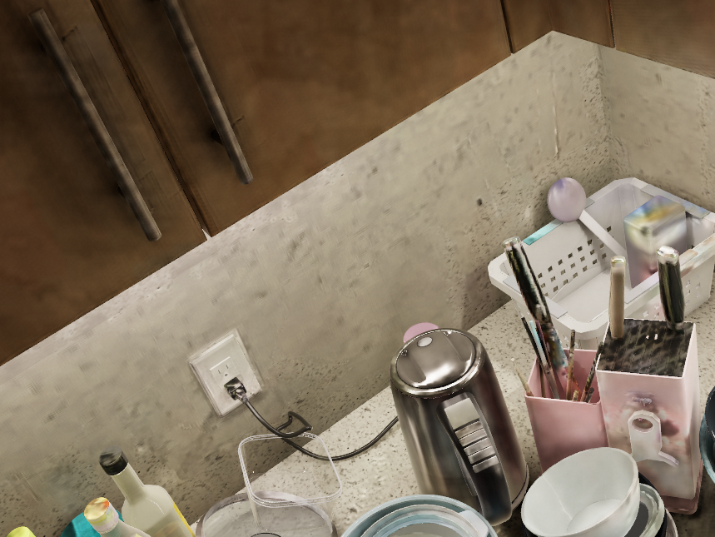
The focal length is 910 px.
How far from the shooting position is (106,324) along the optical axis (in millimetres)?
1134

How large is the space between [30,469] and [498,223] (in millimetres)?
772

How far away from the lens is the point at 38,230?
735 millimetres

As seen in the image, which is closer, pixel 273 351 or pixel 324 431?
pixel 273 351

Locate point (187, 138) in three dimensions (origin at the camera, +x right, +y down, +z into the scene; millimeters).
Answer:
(-144, -110, 772)

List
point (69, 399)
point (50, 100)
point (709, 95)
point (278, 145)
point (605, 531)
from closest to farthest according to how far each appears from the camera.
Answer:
1. point (50, 100)
2. point (278, 145)
3. point (605, 531)
4. point (69, 399)
5. point (709, 95)

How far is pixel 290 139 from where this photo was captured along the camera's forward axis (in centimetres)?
82.8

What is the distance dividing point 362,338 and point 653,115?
0.556m

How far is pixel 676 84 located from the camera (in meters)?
1.292

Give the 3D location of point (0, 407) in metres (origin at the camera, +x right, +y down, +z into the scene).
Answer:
(-0.433, 0.169, 1.103)

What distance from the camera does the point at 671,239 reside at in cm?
137.7

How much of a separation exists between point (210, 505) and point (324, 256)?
0.415 metres

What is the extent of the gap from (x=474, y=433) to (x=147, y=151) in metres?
0.518

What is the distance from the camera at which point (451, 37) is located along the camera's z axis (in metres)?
0.878

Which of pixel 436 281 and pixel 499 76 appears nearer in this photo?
pixel 499 76

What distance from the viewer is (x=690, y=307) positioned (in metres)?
1.390

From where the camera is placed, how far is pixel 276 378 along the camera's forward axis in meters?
1.322

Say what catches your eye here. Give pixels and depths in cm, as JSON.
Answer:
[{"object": "electric kettle", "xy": [479, 456], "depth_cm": 105.2}, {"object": "ladle", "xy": [569, 200], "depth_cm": 142.0}, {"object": "small clear tub", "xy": [295, 480], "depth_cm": 133.5}, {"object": "white bowl", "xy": [608, 496], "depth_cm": 111.2}]
